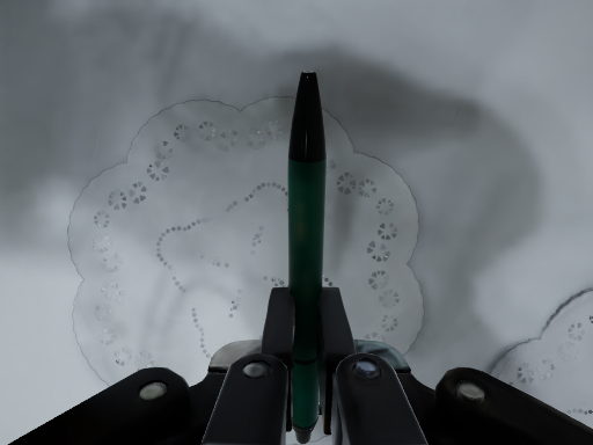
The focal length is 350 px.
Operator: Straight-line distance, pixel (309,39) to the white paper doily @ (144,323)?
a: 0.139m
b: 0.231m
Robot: b
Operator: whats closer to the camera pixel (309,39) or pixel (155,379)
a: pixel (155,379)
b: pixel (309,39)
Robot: a
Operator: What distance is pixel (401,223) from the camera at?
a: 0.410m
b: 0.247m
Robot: b
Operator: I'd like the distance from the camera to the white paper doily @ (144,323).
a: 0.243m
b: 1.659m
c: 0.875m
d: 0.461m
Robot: a
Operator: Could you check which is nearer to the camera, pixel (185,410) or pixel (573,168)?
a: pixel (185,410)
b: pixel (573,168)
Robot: a
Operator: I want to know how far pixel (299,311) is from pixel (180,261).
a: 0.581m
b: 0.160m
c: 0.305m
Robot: b
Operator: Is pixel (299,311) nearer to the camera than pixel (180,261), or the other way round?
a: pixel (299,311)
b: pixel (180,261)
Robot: a
